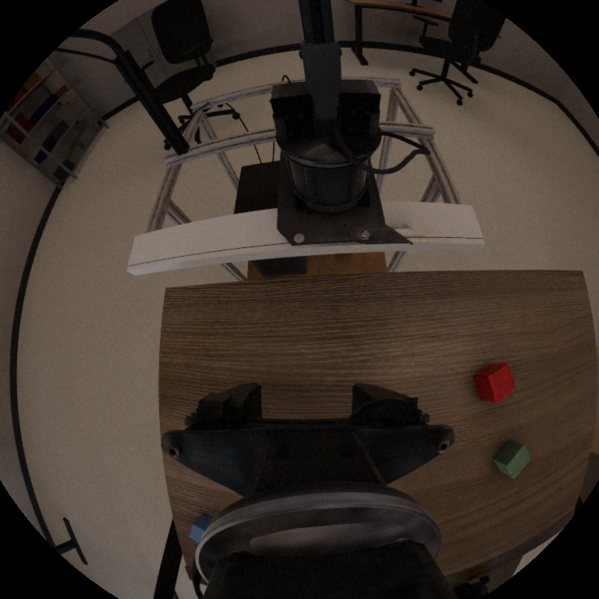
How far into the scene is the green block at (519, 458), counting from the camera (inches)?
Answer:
Depth: 5.3in.
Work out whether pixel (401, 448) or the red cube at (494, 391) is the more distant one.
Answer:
The red cube at (494, 391) is the farther one.
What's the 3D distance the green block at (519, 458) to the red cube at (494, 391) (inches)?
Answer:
Looks like 3.8in.
